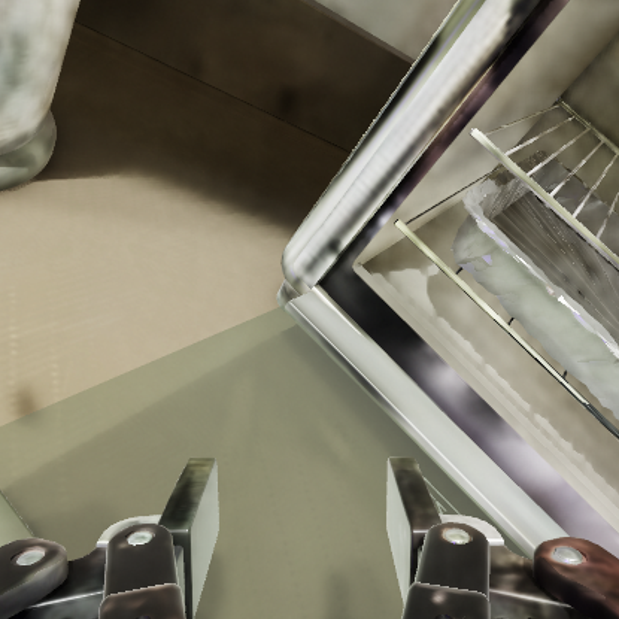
Query: Pick the nearer of the spot at (406,11) and the spot at (516,561).
Result: spot at (516,561)
Query: Pick the nearer of the spot at (72,577) and the spot at (606,148).
Result: spot at (72,577)
Query: Pick the nearer of the spot at (484,476) and the spot at (363,111).
Result: spot at (484,476)
Query: Let me know whether the spot at (279,146) is farther from the camera than 1.1 metres.
Result: no
Query: What's the straight distance from the spot at (516,561) over to the spot at (406,11), in m? Digits only.
Result: 0.502
Query: Estimate the distance that separates the spot at (279,146) and the spot at (72,577). (Unit: m) Digits only.
Result: 0.449
